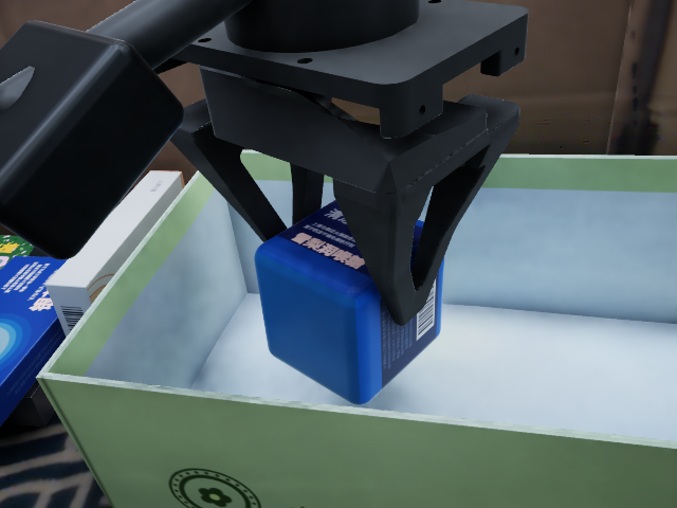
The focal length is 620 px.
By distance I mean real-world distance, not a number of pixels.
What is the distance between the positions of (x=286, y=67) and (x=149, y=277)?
127mm

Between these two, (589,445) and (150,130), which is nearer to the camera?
(150,130)

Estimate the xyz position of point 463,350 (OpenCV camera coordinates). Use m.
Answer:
(0.062, 0.048, 0.306)

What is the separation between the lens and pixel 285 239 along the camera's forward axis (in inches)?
8.98

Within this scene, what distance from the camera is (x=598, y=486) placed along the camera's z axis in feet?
0.546

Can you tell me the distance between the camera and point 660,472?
158mm

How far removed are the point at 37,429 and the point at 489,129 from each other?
0.240 metres

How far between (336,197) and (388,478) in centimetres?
8.6

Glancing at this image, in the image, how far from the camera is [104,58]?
0.116 metres

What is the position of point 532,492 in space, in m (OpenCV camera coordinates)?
(0.055, 0.067, 0.174)

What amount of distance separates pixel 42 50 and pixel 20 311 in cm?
20.5

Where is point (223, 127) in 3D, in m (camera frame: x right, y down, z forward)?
(-0.034, -0.038, 0.184)

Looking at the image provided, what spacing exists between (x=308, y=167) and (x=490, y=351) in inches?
6.94

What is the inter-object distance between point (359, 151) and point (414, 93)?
21 mm

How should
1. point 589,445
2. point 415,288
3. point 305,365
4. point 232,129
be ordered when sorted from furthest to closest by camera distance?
point 305,365 → point 415,288 → point 232,129 → point 589,445

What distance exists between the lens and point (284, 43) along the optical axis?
0.523 feet

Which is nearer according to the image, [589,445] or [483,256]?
[589,445]

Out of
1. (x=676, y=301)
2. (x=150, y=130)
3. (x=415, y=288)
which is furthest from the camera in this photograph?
(x=676, y=301)

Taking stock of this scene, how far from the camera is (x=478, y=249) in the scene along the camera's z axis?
30.9 cm

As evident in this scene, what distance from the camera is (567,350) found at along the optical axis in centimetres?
30.2

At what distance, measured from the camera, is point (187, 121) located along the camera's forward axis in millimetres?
205

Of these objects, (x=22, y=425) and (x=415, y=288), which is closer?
(x=415, y=288)

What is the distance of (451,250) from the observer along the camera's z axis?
313 mm
